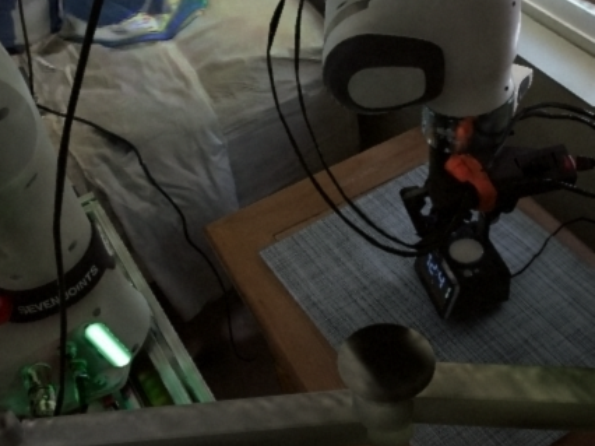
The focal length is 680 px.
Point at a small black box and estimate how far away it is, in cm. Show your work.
Pixel: (465, 266)
Edge pixels: (430, 299), (499, 253)
Span in the image = √((499 − 430)² + (299 − 253)²) = 83 px
Physical span ≈ 10.2 cm
Distance = focal length × physical span ÷ span in the image = 680 × 10.2 ÷ 83 = 83.6 cm
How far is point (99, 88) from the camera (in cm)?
129.3
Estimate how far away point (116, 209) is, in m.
1.207
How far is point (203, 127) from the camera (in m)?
1.212
